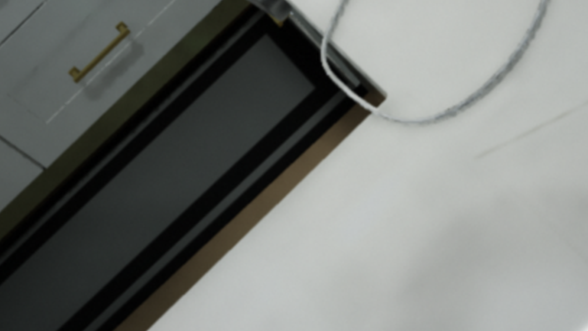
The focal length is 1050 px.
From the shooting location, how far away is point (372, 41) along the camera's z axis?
66.4cm

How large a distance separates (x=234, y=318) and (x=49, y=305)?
5.335ft

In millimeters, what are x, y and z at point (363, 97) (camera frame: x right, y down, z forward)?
(130, -128, 1971)

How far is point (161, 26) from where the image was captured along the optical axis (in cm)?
212.4

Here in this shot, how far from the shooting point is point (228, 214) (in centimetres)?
200.0

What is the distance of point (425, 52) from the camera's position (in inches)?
24.93

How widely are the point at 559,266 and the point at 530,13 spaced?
6.53 inches

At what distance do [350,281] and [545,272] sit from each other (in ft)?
0.37

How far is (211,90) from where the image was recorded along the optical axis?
2.22 meters

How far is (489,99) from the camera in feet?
1.93

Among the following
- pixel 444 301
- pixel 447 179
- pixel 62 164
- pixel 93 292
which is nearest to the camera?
pixel 444 301

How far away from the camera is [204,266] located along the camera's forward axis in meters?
1.97

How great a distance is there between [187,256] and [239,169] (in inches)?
7.74

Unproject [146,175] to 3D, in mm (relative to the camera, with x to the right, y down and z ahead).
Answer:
(-308, 21, 2196)

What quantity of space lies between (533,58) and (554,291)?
0.14 m

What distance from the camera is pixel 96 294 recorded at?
6.869 feet

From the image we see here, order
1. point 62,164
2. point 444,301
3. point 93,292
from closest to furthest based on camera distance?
point 444,301
point 93,292
point 62,164

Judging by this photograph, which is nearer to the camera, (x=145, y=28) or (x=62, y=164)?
(x=145, y=28)

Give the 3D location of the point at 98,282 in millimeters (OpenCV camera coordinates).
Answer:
(-391, 235, 2107)

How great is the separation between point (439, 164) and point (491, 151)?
0.102 feet

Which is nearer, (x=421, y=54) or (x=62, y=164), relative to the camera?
(x=421, y=54)

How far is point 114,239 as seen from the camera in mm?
2148
